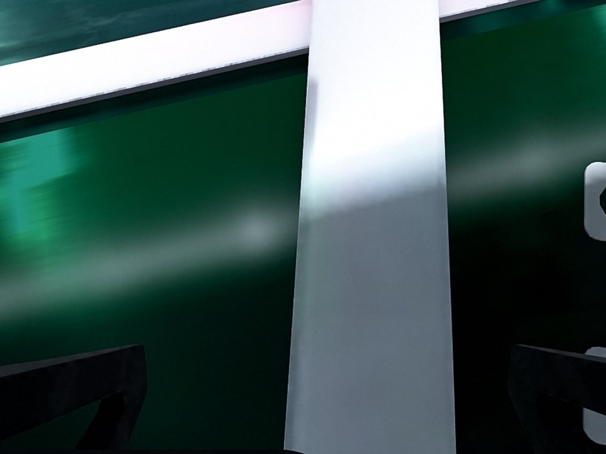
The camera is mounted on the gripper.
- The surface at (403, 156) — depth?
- about 7.9 inches
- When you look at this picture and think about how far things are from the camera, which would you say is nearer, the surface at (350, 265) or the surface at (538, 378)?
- the surface at (538, 378)
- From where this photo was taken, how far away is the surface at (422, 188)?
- about 7.8 inches
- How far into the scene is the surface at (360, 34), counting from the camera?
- about 8.7 inches
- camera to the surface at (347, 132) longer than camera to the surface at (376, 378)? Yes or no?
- yes
